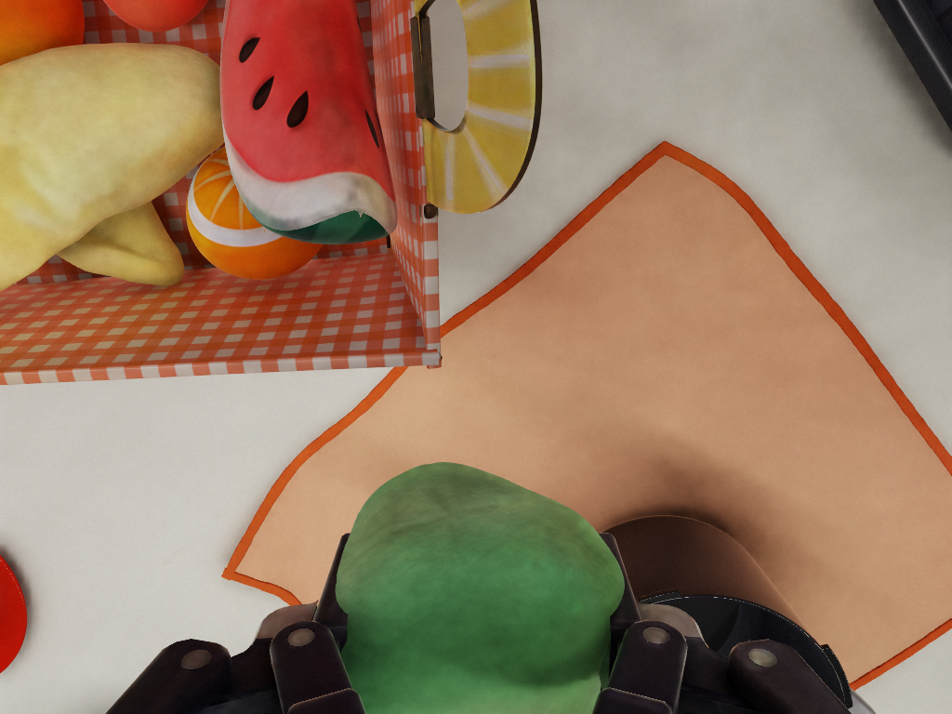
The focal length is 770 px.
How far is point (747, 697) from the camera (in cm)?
13.8
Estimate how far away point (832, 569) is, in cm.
37.3
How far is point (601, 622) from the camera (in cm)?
15.6
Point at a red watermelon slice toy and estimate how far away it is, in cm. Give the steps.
Location: (285, 116)
Endpoints: (224, 135), (376, 104)
Apparent span = sqrt((376 - 224)**2 + (135 - 104)**2) = 155 px
Real span ~ 4.9 cm
Depth = focal length * real span / apparent span = 770 * 4.9 / 155 = 24.3 cm
